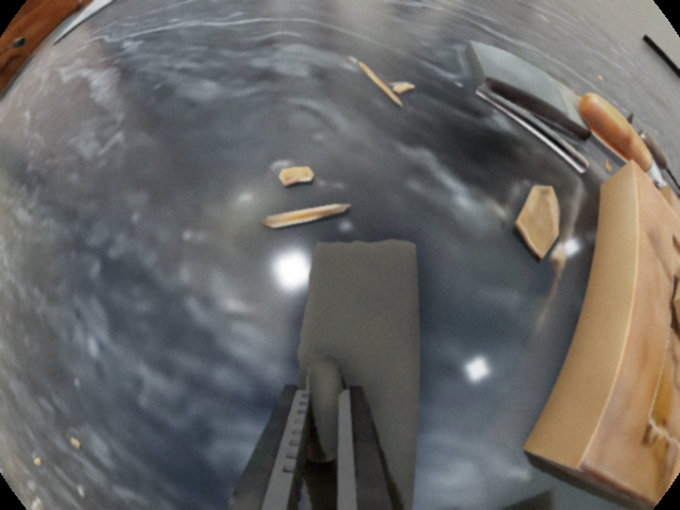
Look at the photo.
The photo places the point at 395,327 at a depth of 0.08 m.
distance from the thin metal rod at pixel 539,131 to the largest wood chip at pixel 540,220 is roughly 0.07 m
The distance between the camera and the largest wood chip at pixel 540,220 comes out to 0.11 m.
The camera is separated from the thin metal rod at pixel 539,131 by 0.13 m.
